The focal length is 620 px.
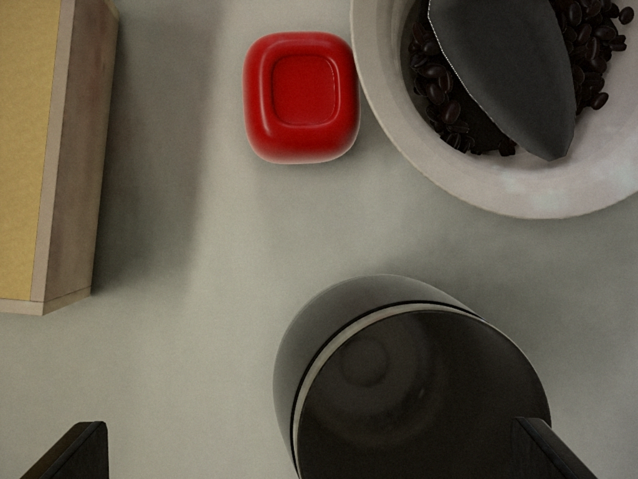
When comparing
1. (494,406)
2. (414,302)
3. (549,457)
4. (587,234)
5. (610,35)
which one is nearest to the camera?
(549,457)

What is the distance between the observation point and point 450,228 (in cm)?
29.5

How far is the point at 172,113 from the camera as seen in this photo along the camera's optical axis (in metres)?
0.281

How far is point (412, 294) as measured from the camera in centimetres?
20.1

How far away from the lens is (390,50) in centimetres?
24.7

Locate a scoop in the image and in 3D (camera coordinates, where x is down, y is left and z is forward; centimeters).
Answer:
[509,80], at (-6.7, -8.0, 25.9)

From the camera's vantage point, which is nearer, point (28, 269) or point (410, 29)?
point (28, 269)

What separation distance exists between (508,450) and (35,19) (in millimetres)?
221

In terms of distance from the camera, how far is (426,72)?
0.847ft

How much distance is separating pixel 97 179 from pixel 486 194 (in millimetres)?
165

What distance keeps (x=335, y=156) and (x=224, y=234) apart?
0.213ft

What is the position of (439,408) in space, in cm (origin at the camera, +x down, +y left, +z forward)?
(7.6, -5.4, 27.8)

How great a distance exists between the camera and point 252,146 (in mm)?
259

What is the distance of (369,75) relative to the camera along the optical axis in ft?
0.768

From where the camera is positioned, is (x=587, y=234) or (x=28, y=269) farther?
(x=587, y=234)

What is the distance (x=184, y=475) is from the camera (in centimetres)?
28.5

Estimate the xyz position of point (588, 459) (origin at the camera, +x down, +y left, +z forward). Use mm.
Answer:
(109, -133, 305)

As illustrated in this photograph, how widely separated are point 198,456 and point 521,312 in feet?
0.551
